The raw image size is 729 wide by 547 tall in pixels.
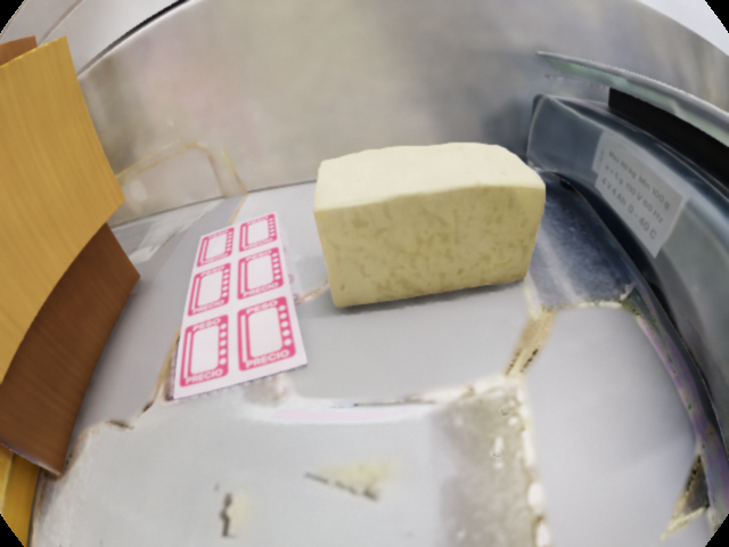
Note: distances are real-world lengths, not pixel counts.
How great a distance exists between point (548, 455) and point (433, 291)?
0.10m

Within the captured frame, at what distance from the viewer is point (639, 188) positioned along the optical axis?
4.66 inches

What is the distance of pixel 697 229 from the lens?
0.08 metres

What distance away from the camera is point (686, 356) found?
0.10 meters

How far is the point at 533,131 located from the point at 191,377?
1.059 feet

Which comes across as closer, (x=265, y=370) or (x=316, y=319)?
(x=265, y=370)

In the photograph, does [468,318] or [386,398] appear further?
[468,318]

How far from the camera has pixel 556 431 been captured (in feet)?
0.32

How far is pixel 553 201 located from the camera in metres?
0.23

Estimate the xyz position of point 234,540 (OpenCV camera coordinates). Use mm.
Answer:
(-53, 109, 80)

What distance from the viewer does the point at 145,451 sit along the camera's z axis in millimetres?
109

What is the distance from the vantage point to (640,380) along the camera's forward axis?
3.97 inches

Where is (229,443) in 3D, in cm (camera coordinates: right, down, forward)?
(-6.3, 7.9, 11.4)

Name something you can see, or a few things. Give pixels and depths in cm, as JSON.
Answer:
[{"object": "weighing scale", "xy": [636, 88], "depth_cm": 9.4}, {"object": "pale yellow cheese block", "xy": [394, 243], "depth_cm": 14.0}]

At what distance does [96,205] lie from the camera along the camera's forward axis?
138mm

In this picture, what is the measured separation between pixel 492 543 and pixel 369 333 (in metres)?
0.12
